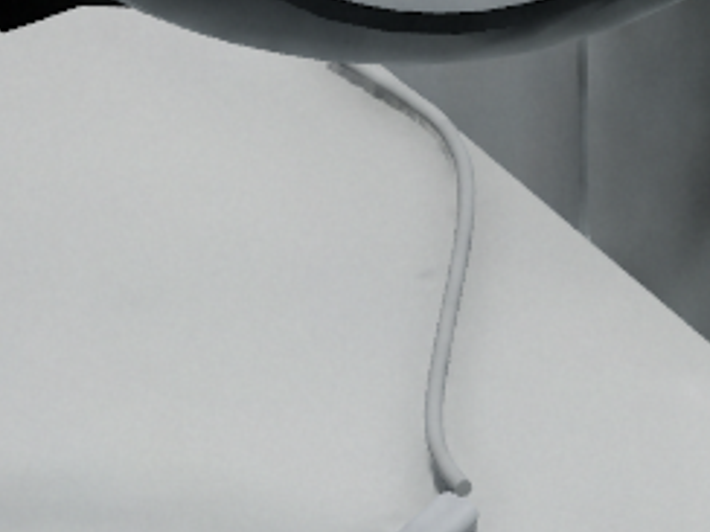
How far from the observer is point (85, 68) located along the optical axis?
3.577 feet

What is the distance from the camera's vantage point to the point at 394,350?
3.353 feet

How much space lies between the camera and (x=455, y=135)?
3.492 ft

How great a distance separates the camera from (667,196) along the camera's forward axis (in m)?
1.451

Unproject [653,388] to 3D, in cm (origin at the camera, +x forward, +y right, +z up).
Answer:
(101.2, 5.1, -2.1)

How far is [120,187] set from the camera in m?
1.061

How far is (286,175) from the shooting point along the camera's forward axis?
3.486 feet

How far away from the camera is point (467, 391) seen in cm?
101.3

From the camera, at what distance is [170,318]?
3.382 ft

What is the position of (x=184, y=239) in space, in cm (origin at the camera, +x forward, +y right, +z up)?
(104.8, -3.0, 0.5)

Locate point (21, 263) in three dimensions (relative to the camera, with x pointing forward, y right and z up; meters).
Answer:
(1.045, -0.058, 0.001)

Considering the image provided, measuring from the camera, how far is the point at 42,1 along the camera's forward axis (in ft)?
2.269

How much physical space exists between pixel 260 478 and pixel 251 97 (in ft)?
0.356
